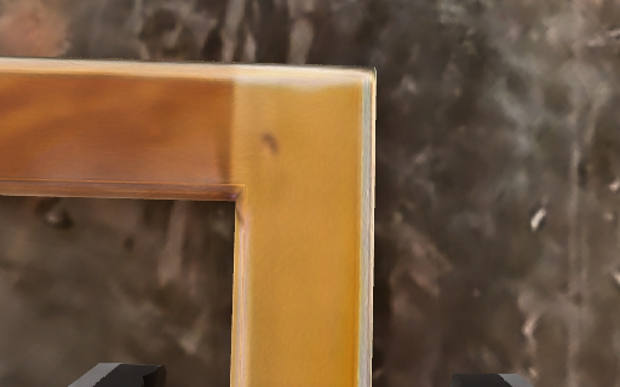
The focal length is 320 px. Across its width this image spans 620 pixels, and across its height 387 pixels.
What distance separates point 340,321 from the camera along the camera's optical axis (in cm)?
9.3

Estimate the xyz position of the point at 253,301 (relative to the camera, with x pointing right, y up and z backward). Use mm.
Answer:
(-16, -31, -93)

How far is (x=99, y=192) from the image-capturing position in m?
0.097

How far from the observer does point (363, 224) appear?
0.095 metres

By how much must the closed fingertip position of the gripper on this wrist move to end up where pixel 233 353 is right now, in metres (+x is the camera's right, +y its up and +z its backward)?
(-0.022, 0.002, -0.016)

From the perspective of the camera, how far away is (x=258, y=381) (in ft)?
0.302

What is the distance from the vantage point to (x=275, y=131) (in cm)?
9.4

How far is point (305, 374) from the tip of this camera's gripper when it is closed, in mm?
13

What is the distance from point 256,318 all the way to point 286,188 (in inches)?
1.52

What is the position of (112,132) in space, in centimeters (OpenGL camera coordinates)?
(-5.7, 1.8, -9.4)

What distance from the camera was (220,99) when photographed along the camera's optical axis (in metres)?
0.094

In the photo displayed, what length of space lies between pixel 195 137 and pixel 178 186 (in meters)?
0.015

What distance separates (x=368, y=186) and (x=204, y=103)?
0.178 ft

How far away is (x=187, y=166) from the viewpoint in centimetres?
9.4

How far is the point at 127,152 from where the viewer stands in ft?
0.307

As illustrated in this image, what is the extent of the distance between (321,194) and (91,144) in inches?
2.69

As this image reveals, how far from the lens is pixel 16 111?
94 mm

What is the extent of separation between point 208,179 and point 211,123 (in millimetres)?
16

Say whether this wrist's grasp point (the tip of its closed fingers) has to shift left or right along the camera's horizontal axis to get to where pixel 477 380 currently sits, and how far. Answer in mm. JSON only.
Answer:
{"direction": "right", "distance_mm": 38}

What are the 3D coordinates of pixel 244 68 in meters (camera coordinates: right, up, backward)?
(-0.020, 0.038, -0.097)

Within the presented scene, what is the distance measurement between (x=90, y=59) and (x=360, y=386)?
0.126 m
